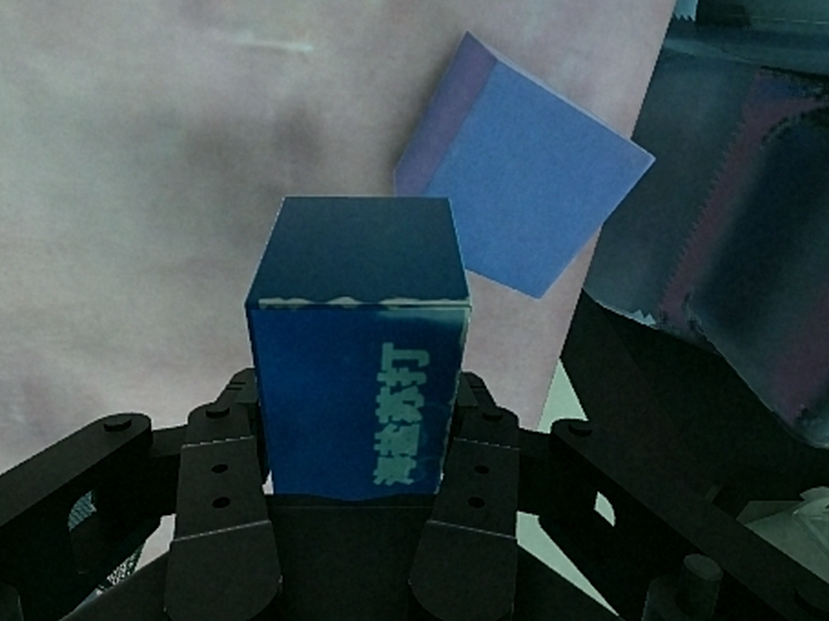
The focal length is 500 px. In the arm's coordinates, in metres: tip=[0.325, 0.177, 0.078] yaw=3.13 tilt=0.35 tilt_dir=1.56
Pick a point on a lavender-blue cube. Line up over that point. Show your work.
Lavender-blue cube: pixel (540, 173)
Going straight down, the gripper lands at: (362, 345)
Offset right in the image ≈ 0.062 m
Offset up in the image ≈ 0.048 m
Image right, in the arm's axes = (cos(yaw), sin(yaw)) = (cos(3.13), sin(3.13)) = (-1.000, 0.012)
Image up, in the arm's axes = (-sin(yaw), cos(yaw)) = (-0.012, -1.000)
Move = offset right * image right + offset up * image up = 0.062 * (-1.000, 0.012) + 0.048 * (-0.012, -1.000) = (-0.063, -0.047) m
New position = tip + move = (0.325, 0.177) + (-0.063, -0.047) = (0.262, 0.130) m
Length of the move = sqrt((-0.063)^2 + (-0.047)^2) = 0.079 m
Lined up before the move (within 0.02 m)? 0.079 >= 0.02, so no
